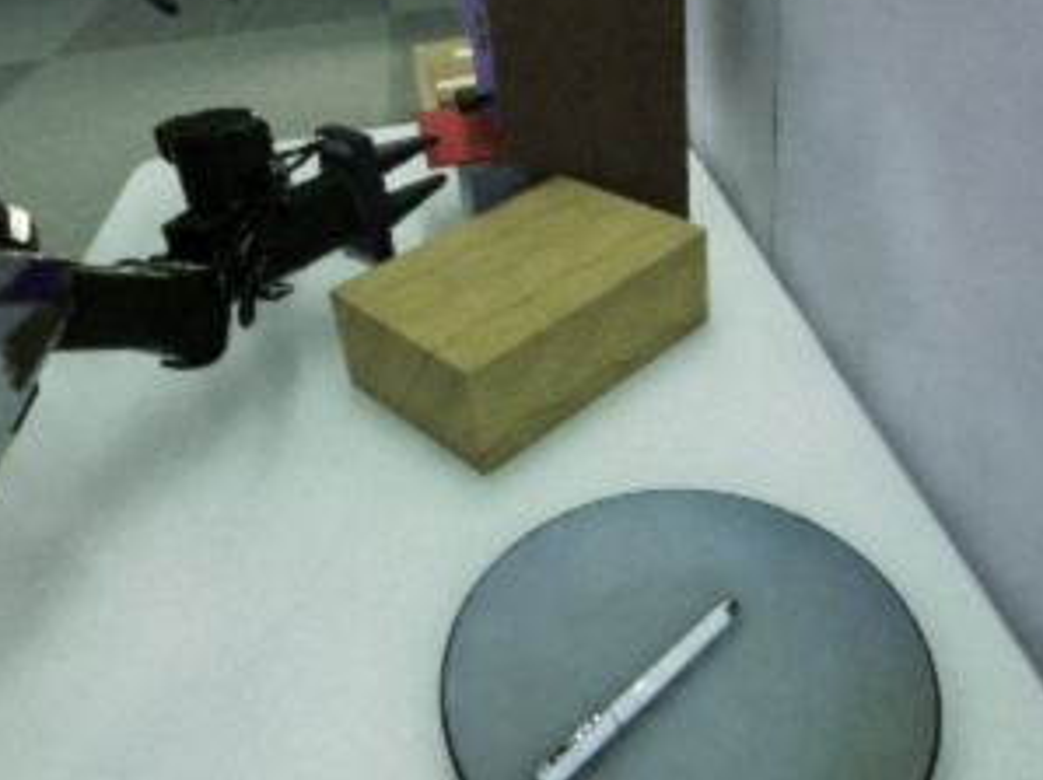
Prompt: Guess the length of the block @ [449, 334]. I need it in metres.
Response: 0.255

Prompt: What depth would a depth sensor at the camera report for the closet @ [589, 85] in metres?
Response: 0.753

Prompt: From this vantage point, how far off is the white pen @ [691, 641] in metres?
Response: 0.471

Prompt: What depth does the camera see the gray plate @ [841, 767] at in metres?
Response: 0.418

